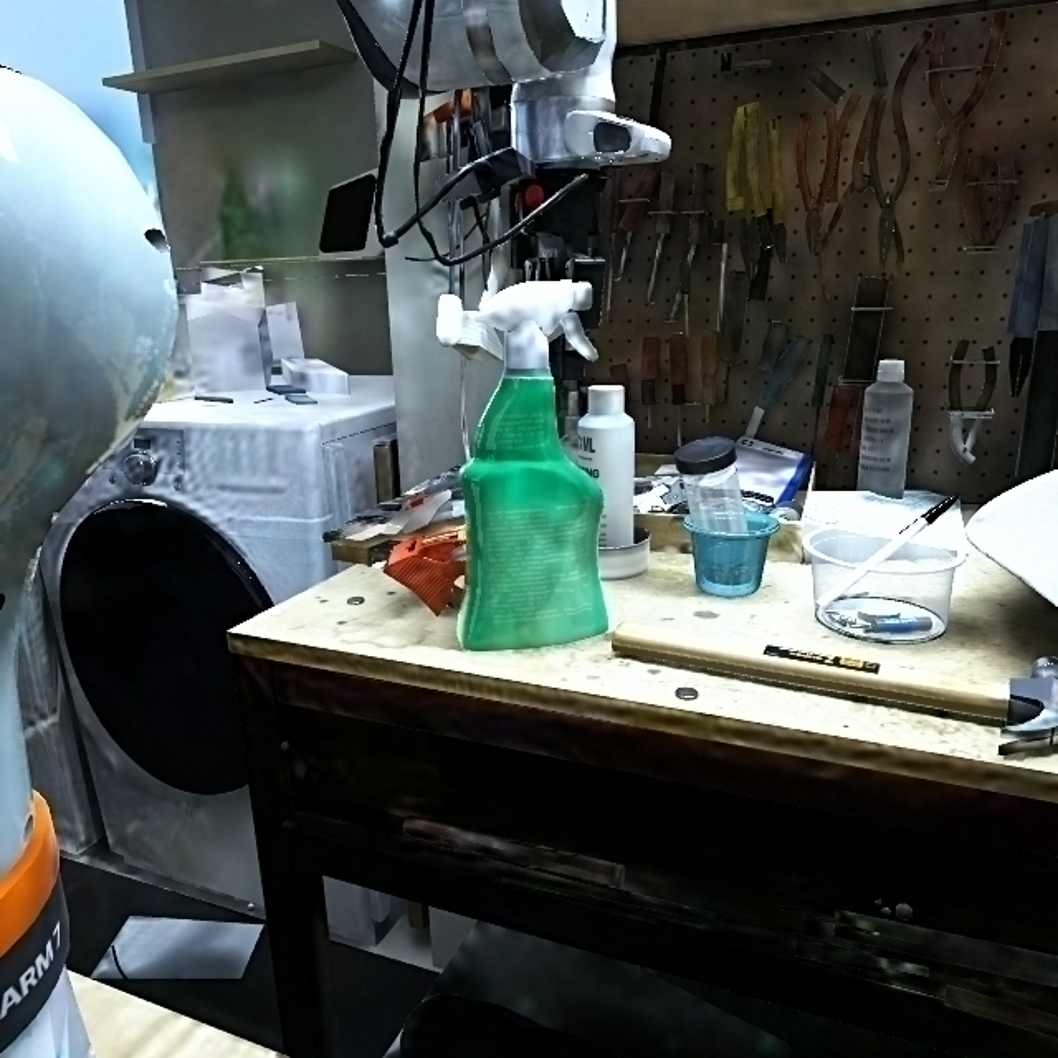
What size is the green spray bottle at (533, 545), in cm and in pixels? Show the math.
Real size ≈ 20.5 cm
Opposite edges: (533, 369), (533, 647)
Apparent size = 647 - 369 = 278 px
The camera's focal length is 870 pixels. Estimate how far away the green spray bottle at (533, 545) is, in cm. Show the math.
Depth = focal length × real size / apparent size = 870 × 20.5 / 278 = 64.2 cm
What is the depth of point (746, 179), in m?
1.035
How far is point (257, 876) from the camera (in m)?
1.690
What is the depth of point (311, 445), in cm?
138.0
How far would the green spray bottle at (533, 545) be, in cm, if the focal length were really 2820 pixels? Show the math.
Depth = focal length × real size / apparent size = 2820 × 20.5 / 278 = 207.9 cm
